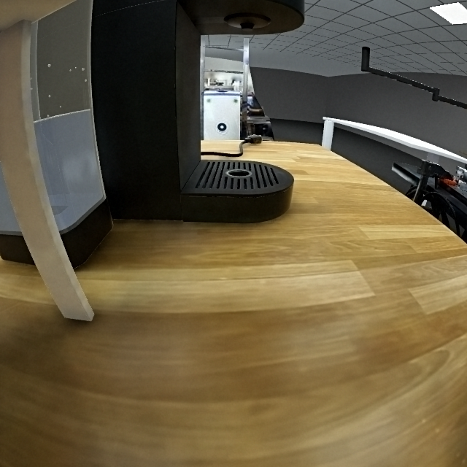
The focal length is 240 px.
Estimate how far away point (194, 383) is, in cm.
9.3
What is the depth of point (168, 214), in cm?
21.3
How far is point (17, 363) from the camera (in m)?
0.081
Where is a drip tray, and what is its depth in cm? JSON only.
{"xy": [255, 200], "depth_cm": 20.5}
